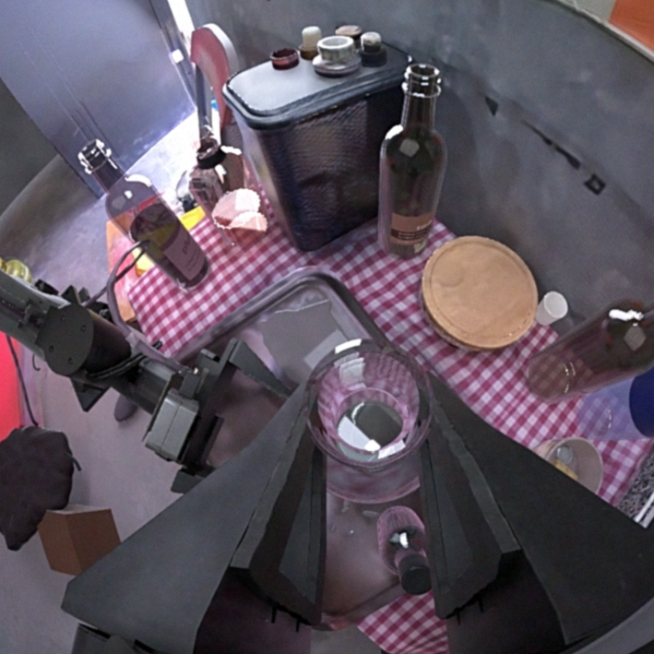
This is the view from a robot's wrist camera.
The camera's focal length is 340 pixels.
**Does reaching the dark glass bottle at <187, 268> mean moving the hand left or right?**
Hmm, left.

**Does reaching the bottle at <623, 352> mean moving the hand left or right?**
Hmm, right.

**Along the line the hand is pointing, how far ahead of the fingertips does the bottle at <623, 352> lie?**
10.0 cm forward.

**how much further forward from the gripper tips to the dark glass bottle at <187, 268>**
About 32.9 cm.

